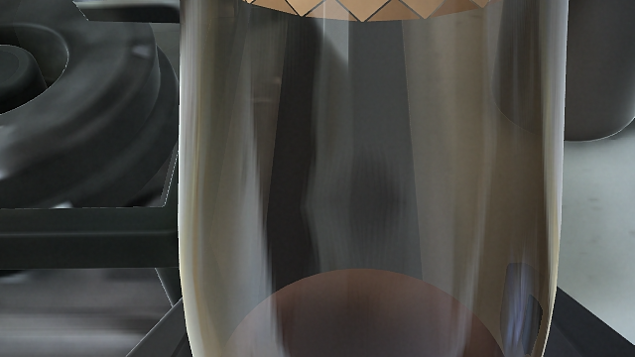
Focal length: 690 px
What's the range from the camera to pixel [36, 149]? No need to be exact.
About 9 inches.
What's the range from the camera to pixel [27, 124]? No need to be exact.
About 9 inches.
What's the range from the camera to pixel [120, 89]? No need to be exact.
About 10 inches.
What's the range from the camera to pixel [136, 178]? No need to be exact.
About 10 inches.
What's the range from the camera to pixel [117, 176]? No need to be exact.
About 10 inches.
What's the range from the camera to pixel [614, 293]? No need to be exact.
About 9 inches.
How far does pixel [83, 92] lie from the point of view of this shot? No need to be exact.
About 10 inches.
